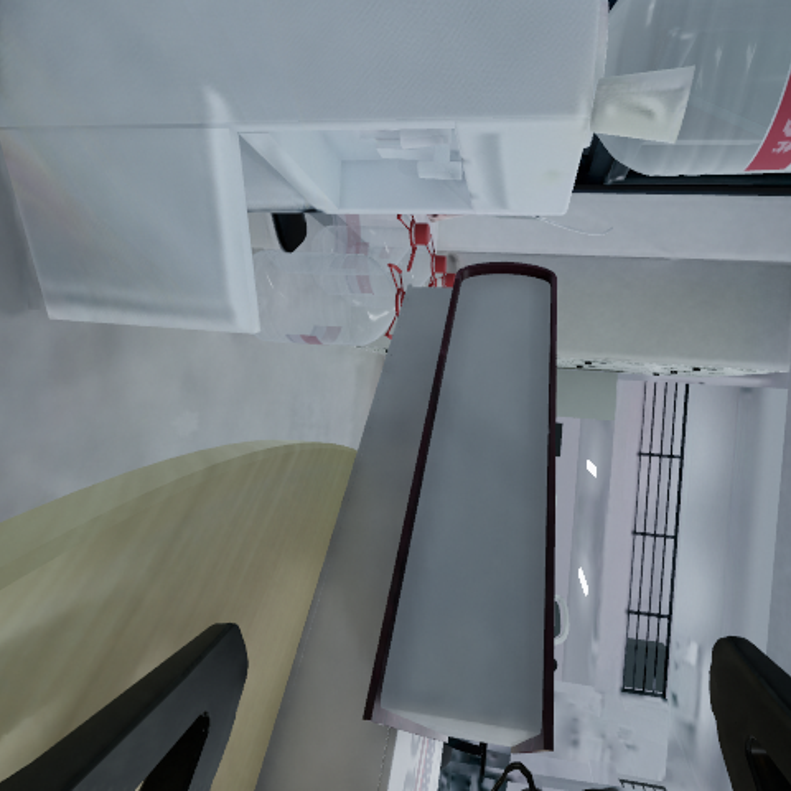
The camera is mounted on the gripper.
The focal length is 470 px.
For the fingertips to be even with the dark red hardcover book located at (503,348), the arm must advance 4.0 inches.
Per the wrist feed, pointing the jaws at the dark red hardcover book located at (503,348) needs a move up.
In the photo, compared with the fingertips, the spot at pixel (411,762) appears lower.
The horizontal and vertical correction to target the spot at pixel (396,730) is 0.9 inches left and 2.7 inches down.
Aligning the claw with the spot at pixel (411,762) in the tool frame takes 0.8 inches left and 4.3 inches down.
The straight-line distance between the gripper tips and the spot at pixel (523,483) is 2.2 inches.
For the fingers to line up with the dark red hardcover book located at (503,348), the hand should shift 0.4 inches right.
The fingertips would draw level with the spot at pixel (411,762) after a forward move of 1.3 inches.
